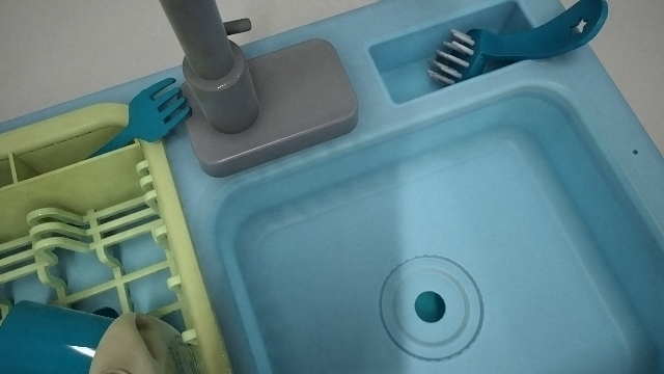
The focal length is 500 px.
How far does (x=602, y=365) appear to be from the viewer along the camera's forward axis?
0.274 metres

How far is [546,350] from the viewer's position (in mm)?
277

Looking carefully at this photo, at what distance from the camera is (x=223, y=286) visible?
0.752ft

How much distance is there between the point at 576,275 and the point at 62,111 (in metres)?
0.295

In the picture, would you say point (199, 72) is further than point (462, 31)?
No

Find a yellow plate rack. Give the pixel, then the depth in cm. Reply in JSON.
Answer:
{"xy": [144, 175], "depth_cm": 25.0}

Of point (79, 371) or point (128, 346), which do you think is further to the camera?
point (79, 371)

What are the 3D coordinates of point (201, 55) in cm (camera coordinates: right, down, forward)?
(-4.7, -4.8, 18.3)

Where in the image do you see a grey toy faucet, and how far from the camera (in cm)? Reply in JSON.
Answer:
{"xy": [315, 85], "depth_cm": 24.5}

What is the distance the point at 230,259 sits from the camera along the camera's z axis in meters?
0.262

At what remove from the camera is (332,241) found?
11.71 inches

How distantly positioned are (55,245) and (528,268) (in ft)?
0.838

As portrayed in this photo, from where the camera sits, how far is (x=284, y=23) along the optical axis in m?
0.392

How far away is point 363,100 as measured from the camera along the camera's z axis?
0.260 m

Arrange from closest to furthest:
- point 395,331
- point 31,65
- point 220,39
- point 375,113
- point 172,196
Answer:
1. point 220,39
2. point 172,196
3. point 375,113
4. point 395,331
5. point 31,65

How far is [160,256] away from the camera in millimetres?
292

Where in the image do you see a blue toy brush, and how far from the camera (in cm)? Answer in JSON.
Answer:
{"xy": [477, 50], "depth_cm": 27.4}

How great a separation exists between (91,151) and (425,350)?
0.695ft

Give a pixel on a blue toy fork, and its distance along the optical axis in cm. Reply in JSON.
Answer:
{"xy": [156, 124], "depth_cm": 24.0}

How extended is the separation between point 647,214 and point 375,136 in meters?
0.136

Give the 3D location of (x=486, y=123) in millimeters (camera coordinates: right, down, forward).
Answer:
(91, -38, 298)
